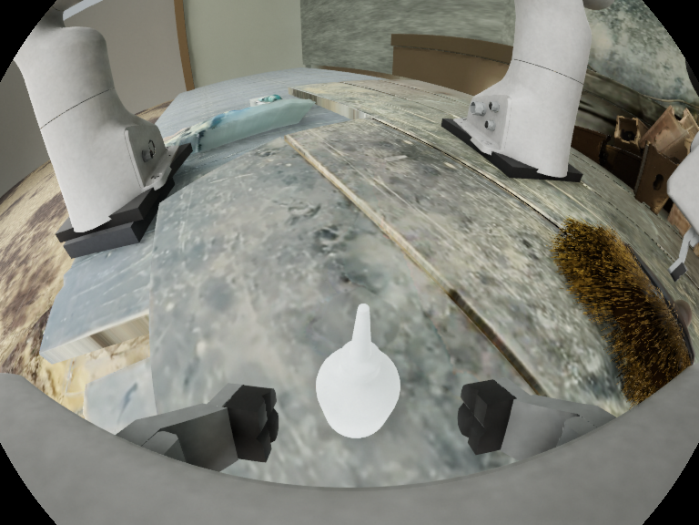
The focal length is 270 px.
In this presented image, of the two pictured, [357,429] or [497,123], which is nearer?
[357,429]

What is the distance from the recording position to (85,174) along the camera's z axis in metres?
0.185

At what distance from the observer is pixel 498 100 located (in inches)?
11.52

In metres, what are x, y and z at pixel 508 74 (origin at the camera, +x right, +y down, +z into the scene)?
(0.221, -0.261, 0.267)

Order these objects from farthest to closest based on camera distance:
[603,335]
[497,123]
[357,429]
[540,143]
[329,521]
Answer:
[497,123] > [540,143] > [603,335] > [357,429] > [329,521]

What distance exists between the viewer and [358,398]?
75 mm

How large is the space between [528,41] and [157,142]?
53.1 cm

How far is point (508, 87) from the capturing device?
27.1cm

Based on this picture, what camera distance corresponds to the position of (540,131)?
26.1 cm

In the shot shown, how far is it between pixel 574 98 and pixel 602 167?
35.8 cm

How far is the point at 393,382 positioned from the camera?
0.082 meters

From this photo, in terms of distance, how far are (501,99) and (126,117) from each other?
49.0cm

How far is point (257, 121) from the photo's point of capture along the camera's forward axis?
44.3 centimetres

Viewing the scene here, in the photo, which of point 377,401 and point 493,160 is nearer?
point 377,401

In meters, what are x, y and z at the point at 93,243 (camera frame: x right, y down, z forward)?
(-0.318, -0.023, 0.229)

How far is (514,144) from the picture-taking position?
11.42 inches

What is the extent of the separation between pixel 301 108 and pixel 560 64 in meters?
0.452
